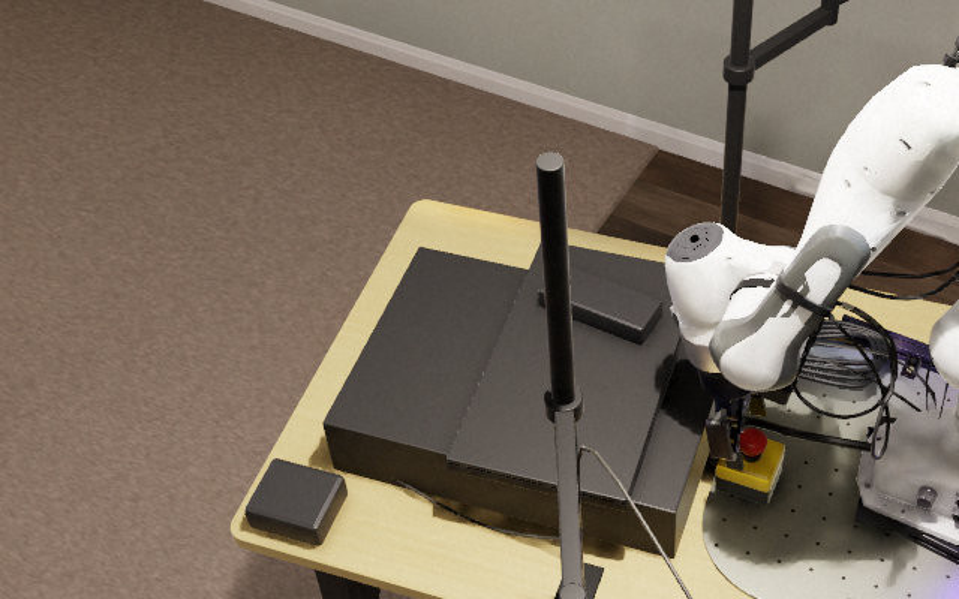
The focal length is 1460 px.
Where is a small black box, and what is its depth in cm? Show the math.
Position in the image: (276, 497)
Opposite edges: (255, 489), (338, 513)
Size in the image = √((338 − 255)² + (513 − 489)²) = 86 px
Actual size ≈ 11.5 cm
Depth = focal length × actual size ÷ size in the image = 1460 × 11.5 ÷ 86 = 195.2 cm
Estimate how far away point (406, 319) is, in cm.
205.0
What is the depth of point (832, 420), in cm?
199.6
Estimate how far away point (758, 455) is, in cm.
188.2
